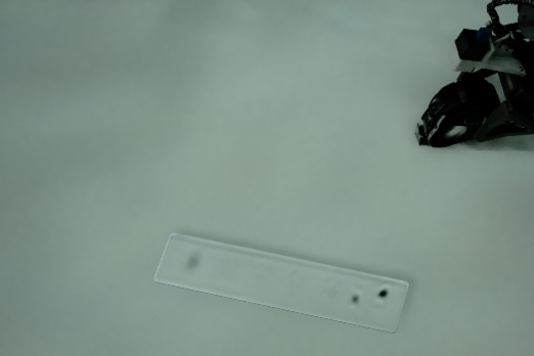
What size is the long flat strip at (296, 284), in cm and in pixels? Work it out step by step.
Physical span ≈ 29.5 cm
Edge pixels: (162, 256), (403, 307)
Span in the image = √((403 - 162)² + (307 - 256)²) = 246 px
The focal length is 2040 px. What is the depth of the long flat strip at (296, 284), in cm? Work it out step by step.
Depth = focal length · physical span / span in the image = 2040 · 29.5 / 246 = 244.6 cm
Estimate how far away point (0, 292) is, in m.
2.406
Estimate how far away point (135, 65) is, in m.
2.611
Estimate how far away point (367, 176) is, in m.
2.510
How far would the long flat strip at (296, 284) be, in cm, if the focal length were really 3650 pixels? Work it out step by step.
Depth = focal length · physical span / span in the image = 3650 · 29.5 / 246 = 437.7 cm
